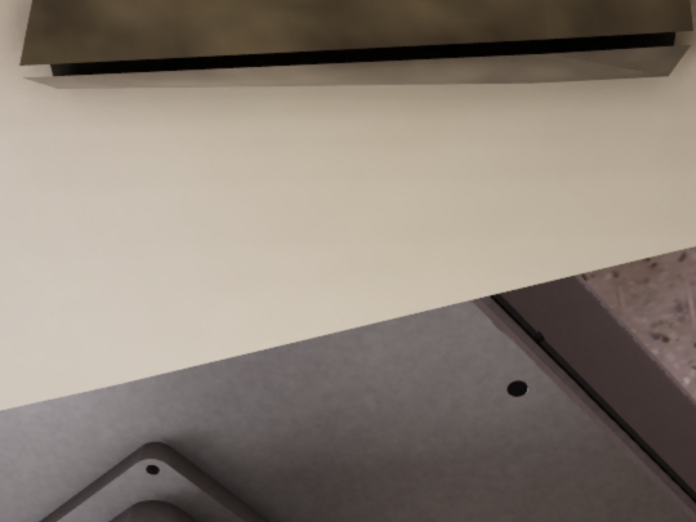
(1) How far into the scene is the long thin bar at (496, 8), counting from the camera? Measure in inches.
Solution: I'd estimate 3.8 in.
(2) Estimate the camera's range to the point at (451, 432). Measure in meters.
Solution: 0.477 m or so.
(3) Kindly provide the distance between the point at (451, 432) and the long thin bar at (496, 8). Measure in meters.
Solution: About 0.397 m, straight-line.
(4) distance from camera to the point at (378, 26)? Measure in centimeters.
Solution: Estimated at 9.6 cm.
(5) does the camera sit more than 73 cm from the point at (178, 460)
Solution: No.
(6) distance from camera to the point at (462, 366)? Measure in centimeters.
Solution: Close to 45.5 cm.
